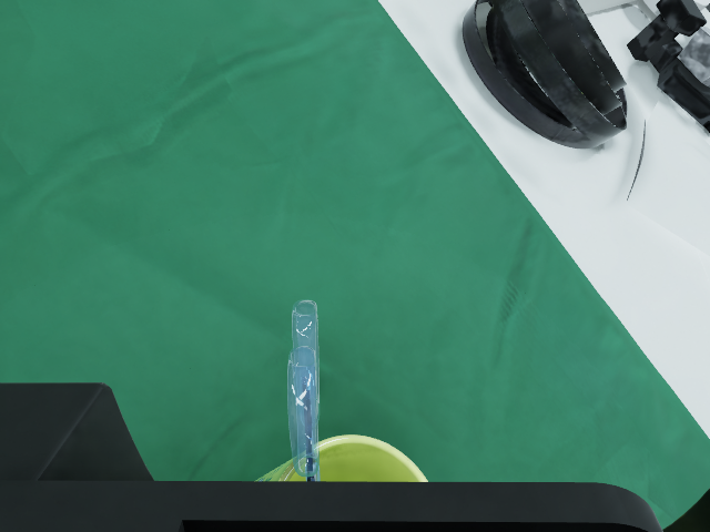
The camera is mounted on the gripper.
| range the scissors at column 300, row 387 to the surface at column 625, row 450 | 15.1 inches |
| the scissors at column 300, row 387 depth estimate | 7.8 inches |
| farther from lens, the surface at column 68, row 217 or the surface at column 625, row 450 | the surface at column 625, row 450 |
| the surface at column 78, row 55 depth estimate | 16.5 inches |
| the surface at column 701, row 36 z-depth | 32.7 inches |
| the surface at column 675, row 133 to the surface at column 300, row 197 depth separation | 15.4 inches |
